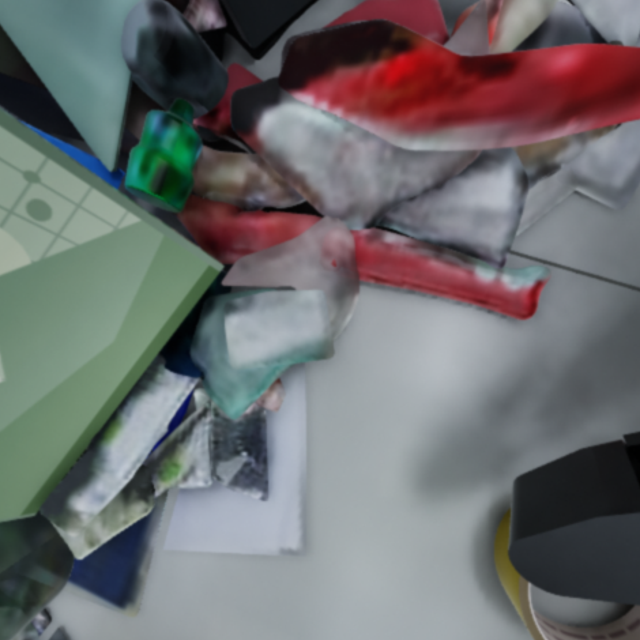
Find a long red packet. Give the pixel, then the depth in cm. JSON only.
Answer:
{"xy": [447, 266], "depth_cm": 17.8}

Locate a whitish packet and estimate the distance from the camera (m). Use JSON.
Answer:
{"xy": [357, 166], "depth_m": 0.160}

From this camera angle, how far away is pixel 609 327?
18.3cm

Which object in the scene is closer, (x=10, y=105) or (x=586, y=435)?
(x=586, y=435)

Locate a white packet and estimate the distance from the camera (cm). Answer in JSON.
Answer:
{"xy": [165, 398], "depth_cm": 19.4}

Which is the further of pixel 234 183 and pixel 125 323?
pixel 234 183

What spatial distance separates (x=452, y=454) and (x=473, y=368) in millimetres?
55

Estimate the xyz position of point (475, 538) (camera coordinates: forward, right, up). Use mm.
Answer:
(184, 96, -134)

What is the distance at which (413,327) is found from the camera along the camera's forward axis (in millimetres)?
197

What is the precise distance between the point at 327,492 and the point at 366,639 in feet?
0.30

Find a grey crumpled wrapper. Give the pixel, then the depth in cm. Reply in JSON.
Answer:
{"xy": [494, 179], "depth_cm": 17.1}

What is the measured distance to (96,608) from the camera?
21.2 centimetres

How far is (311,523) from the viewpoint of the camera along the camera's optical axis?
19.7cm

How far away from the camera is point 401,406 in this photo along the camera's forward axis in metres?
0.20

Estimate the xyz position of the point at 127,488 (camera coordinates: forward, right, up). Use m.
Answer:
(0.192, -0.124, -0.109)

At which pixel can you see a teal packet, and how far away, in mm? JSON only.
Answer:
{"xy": [290, 320], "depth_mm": 176}

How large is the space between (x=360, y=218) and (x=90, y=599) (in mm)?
322

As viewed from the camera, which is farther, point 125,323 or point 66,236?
point 125,323

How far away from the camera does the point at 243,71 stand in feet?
0.64

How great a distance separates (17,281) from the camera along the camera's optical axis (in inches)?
4.80

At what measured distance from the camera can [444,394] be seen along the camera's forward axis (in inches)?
7.55

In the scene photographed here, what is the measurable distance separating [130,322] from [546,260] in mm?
247
